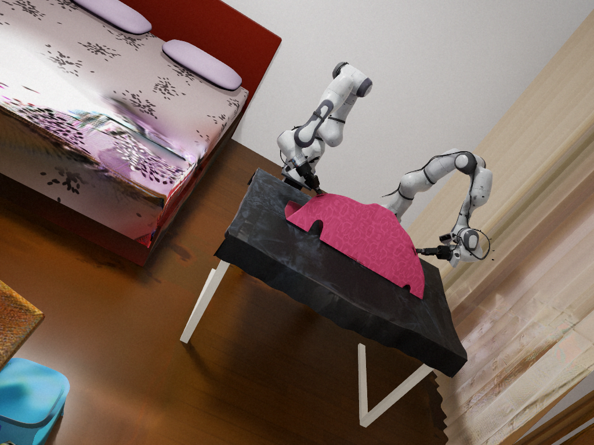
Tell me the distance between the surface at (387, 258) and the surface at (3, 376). Approximately 5.5 ft.
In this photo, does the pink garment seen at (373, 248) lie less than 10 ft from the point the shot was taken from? Yes.
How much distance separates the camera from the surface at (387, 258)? Approximately 7.5 ft.
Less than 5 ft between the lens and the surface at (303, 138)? No.
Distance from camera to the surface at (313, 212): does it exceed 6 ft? Yes.
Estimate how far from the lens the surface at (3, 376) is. Approximately 5.0 ft.
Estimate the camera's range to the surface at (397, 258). Approximately 7.6 ft.
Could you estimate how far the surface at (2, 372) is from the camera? Approximately 5.1 ft.
